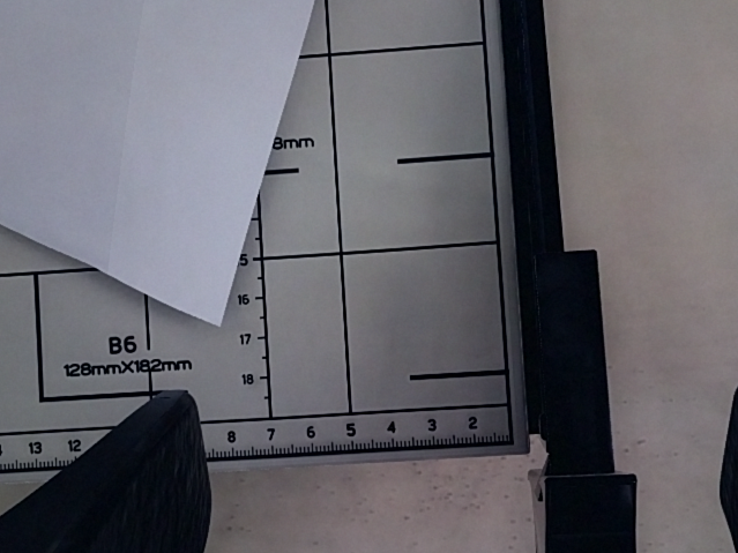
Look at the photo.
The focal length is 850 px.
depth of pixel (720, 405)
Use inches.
~9.3 in

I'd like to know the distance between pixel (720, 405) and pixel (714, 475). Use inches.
~0.8 in

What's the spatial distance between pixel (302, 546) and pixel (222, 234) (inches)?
~3.8 in

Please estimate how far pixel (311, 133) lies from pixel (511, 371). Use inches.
~3.0 in

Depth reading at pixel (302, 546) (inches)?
~9.8 in

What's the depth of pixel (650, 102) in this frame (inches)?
~9.4 in

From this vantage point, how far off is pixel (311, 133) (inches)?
~8.4 in

